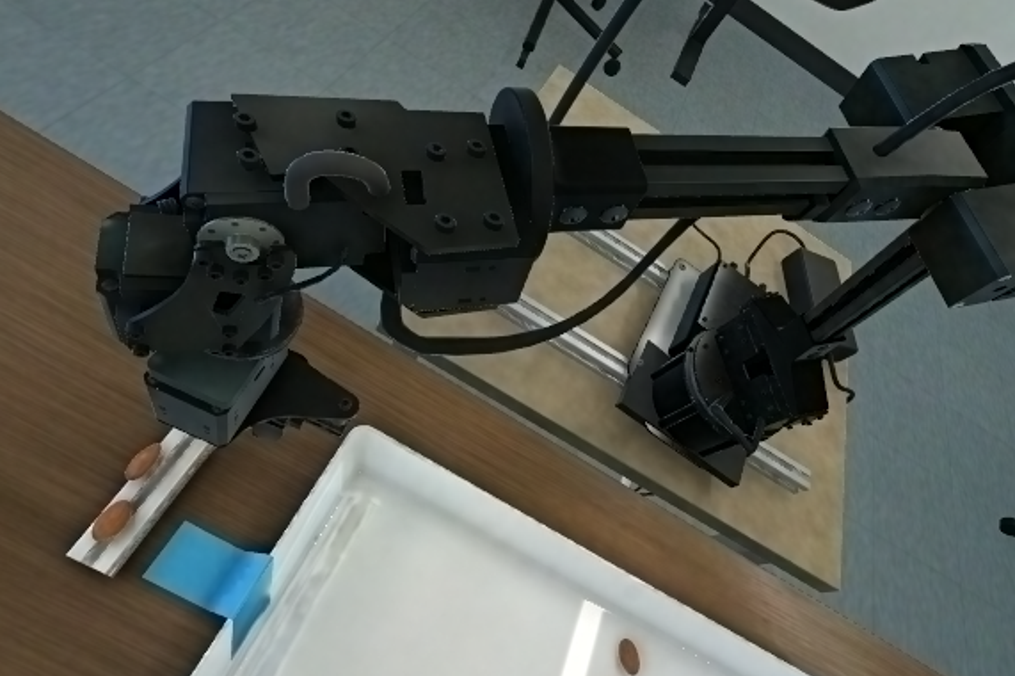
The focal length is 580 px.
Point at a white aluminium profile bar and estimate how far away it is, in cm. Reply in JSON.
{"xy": [176, 472], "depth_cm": 29.7}
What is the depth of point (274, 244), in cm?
14.8
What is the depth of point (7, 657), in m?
0.257
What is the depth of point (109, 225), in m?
0.164
